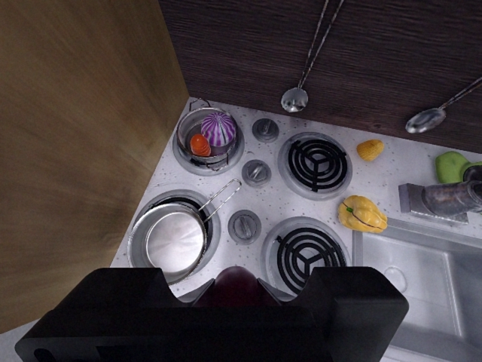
1. Relative to the claw's center line in the wrist camera, how far up or down is the yellow bell pepper at (x=357, y=206), in mm?
up: 21
2. how far in front of the tool tip is the yellow bell pepper at (x=357, y=206), along the approach
In mm, please.
95
3. How far is the silver pan at (x=154, y=242) beyond where the jaws currently end, along the gripper axis, in mm?
84
4. How far is the silver pan at (x=154, y=242) displaced sideways from the gripper fingers, in mm?
left: 113
5. left or right for the yellow bell pepper at (x=357, y=206)
right
